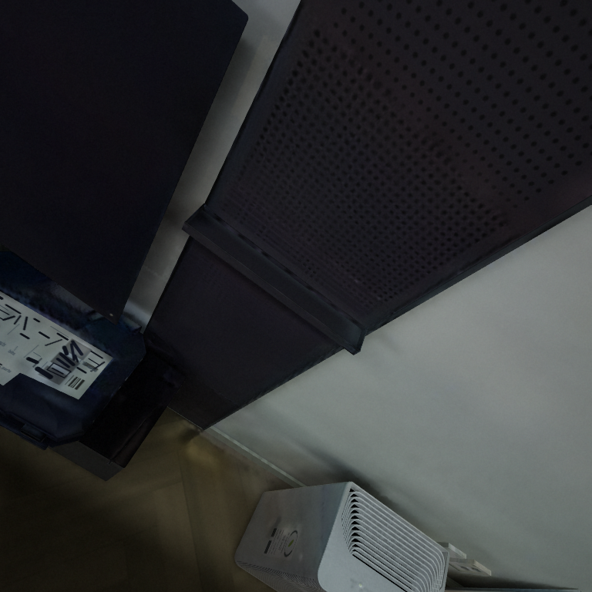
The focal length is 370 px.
Measured from the camera, the farther of pixel 295,14 and pixel 405,186 is pixel 405,186.
Comparing pixel 17,89 with pixel 84,529, the nearer to the camera is pixel 17,89.
Of pixel 219,510 and pixel 31,556, the more distant from the viewpoint is pixel 219,510.
The distance from pixel 295,14 to pixel 219,510 is 51 inches.
The range from the camera to pixel 206,485 is 47 inches.
From pixel 405,186 to pixel 17,89 it is 19 inches.
